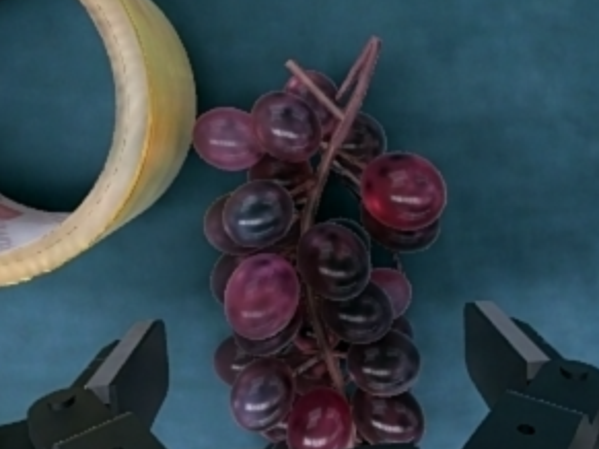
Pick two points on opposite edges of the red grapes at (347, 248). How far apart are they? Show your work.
True size ≈ 6.5 cm
Edges: (216, 261), (434, 241)
Size in the image = sqrt((434 - 216)^2 + (261 - 241)^2) = 219 px
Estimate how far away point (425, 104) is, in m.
0.169
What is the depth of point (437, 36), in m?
0.167
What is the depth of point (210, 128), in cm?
14.0
